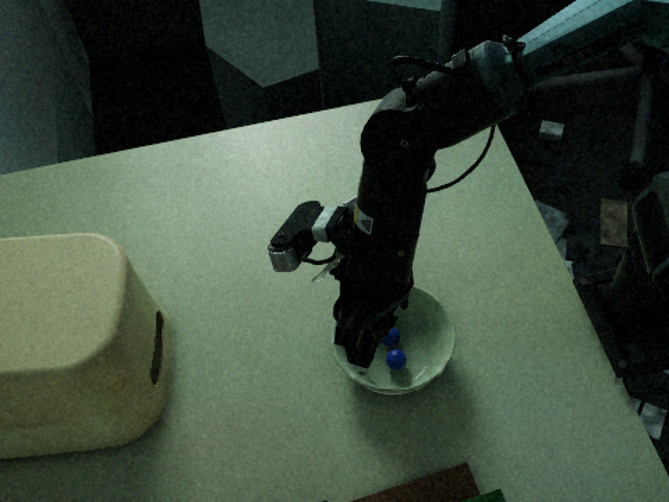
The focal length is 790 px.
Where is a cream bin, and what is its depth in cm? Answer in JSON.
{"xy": [24, 336], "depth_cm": 69.7}
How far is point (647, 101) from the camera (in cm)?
196.5
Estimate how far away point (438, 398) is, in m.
0.818
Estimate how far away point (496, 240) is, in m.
0.933
